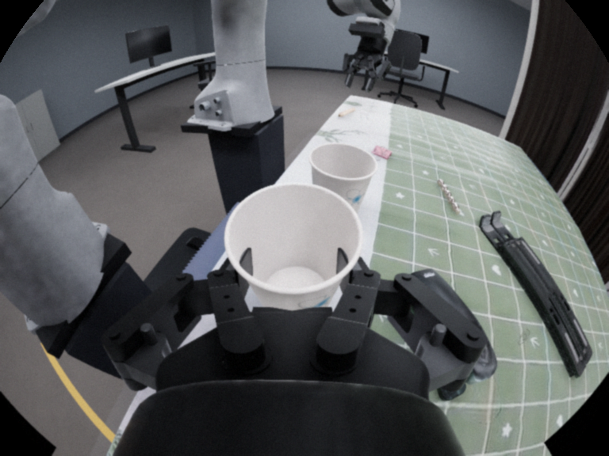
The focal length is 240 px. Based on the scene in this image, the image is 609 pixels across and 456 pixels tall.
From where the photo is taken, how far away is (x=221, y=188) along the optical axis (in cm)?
62.7

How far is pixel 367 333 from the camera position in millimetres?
72

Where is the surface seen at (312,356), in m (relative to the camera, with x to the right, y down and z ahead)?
(0.002, 0.037, 0.062)

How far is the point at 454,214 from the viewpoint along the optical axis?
0.997 ft

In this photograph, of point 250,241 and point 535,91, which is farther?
point 535,91

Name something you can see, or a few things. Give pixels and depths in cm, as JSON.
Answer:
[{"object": "black folding stand", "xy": [557, 315], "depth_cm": 15.9}, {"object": "paper cup", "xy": [278, 240], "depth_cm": 17.4}]

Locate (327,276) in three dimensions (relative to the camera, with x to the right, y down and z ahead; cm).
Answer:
(1.8, 3.7, 18.0)

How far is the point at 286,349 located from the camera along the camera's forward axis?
0.216 ft

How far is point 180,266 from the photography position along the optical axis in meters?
0.888

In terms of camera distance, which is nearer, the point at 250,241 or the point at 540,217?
the point at 250,241

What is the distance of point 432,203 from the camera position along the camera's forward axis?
320mm

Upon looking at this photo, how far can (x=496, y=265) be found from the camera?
0.237m

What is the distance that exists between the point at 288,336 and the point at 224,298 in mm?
29

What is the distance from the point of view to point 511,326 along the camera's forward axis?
0.177 m

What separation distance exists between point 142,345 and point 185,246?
3.321 ft

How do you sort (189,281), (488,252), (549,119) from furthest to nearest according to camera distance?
(549,119) > (488,252) > (189,281)

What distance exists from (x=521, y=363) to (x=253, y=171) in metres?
0.600

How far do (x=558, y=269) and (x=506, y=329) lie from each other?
0.674ft
